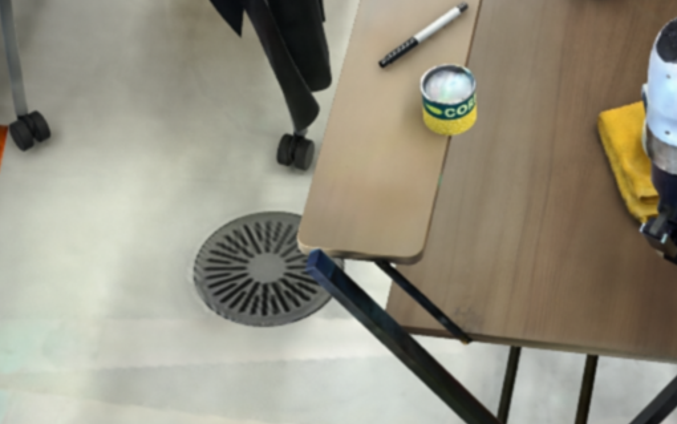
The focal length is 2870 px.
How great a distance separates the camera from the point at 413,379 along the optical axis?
4224 mm

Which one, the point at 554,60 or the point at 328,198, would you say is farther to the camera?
the point at 554,60

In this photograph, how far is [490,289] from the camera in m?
3.411

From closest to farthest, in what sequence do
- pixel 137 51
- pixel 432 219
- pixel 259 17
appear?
pixel 432 219
pixel 259 17
pixel 137 51

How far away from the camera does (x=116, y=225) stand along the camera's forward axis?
14.639ft

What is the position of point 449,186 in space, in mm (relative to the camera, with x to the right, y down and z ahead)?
(136, -31, 3521)

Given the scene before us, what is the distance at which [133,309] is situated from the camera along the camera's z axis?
4347mm

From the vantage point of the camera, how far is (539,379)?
4.209 meters

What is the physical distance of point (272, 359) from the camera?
167.93 inches

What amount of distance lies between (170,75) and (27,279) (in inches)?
18.52

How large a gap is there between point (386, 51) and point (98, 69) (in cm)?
127.1

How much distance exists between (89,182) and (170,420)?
1.637ft

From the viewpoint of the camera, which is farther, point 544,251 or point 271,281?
point 271,281

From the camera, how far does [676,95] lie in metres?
3.083

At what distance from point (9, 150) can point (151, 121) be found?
23.1 cm

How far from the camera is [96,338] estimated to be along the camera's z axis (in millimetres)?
4314

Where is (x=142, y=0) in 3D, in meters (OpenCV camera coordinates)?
(-0.326, -0.352, 4.790)

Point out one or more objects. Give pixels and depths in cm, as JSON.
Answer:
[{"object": "corn can", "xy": [457, 88], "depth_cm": 338.5}]
